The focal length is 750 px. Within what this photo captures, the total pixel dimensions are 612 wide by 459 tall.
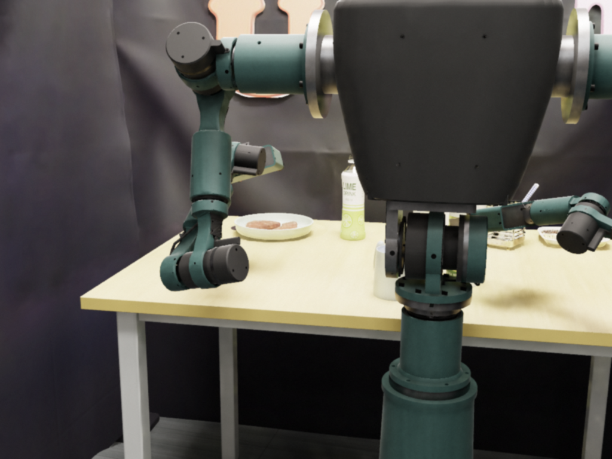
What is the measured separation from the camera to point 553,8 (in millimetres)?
1042

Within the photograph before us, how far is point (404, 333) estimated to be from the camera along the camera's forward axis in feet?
4.03

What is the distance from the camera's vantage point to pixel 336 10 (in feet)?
3.65

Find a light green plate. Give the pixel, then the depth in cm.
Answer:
[306, 226], 192.4 cm

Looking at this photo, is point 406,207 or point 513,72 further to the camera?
point 406,207

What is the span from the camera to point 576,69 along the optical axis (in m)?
1.04

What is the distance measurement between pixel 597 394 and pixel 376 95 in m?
1.31

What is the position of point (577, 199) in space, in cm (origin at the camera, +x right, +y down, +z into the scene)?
(46.5, -5.2, 129.3)

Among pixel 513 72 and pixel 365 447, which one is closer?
pixel 513 72

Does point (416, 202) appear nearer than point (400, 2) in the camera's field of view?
No

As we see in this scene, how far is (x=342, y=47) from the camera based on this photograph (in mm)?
1110

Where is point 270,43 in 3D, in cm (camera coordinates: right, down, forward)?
(-5.5, -28.7, 116.3)

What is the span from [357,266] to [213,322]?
1.215 feet

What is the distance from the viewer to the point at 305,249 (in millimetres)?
1828

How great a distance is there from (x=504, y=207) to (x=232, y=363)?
112.1 cm

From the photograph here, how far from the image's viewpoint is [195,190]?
120.8cm

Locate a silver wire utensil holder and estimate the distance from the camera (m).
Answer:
(509, 238), 1.819 m

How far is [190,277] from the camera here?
1181mm

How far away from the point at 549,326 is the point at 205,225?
62.2 cm
